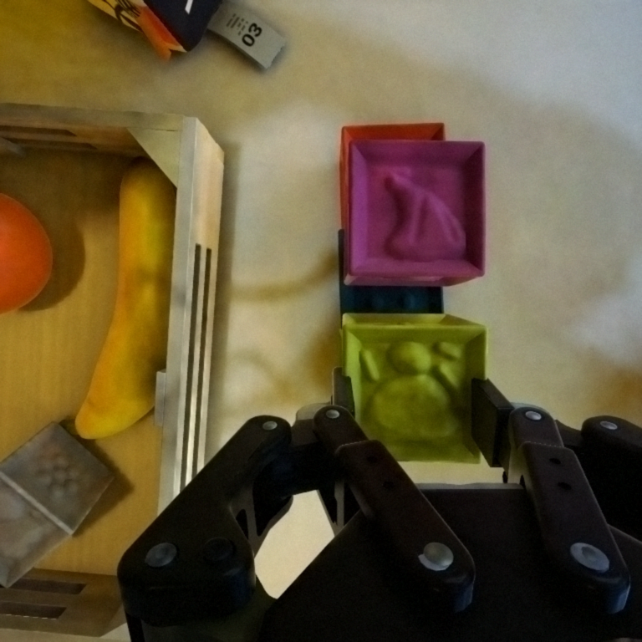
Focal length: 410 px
(1) What depth would a depth sensor at the camera report for the magenta block at column 406, row 230, in cm? A rough figure will do. Answer in JSON.
Solution: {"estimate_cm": 16}
(2) What's the depth to point column 135, row 44, in cm? A rough figure will do. Answer in JSON.
Solution: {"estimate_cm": 26}
(3) Could you estimate how far point column 503, row 511 is from the camera, in cm? A rough figure will do. Answer in JSON.
Solution: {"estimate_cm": 9}
(4) Tell me how far into the scene point column 262, row 580 sits, measured from the camera. Measure in cm. A rough figure will do. Answer in JSON.
Solution: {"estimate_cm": 28}
(5) I need to know: is point column 165, row 592 over 4 centimeters from the camera? Answer in JSON.
Solution: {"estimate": true}
(6) At what distance from the camera does the gray brown block at column 59, row 471 appear, in cm? A rough figure will do. Answer in JSON.
Solution: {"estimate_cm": 24}
(7) What's the 3D distance point column 201, row 430 to the gray brown block at column 59, row 471, in cm? A rough figure will do. Answer in JSON.
Solution: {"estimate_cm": 8}
